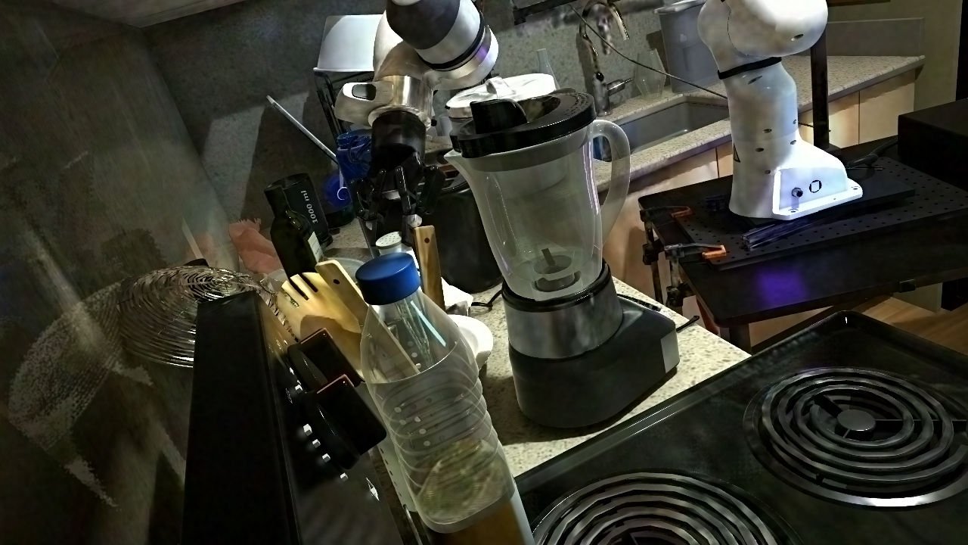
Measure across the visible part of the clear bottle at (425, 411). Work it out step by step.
Real size ≈ 7.1 cm
Opposite edges: (386, 426), (482, 391)
Apparent size = sqrt((482 - 386)^2 + (426 - 391)^2) = 102 px
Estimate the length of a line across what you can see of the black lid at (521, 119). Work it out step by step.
Real size ≈ 14.6 cm
Opposite edges: (449, 134), (594, 106)
Apparent size = sqrt((594 - 449)^2 + (134 - 106)^2) = 148 px
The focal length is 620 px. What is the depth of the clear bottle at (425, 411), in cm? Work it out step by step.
Distance = focal length * real size / apparent size = 620 * 7.1 / 102 = 43.2 cm
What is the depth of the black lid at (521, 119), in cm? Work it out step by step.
Distance = focal length * real size / apparent size = 620 * 14.6 / 148 = 61.2 cm
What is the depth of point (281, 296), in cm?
59.0
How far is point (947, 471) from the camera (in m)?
0.483
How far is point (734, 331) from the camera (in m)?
1.260
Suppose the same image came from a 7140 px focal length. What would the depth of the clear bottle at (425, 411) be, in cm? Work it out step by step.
Distance = focal length * real size / apparent size = 7140 * 7.1 / 102 = 497.0 cm
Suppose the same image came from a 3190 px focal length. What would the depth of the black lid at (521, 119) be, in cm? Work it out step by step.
Distance = focal length * real size / apparent size = 3190 * 14.6 / 148 = 314.7 cm
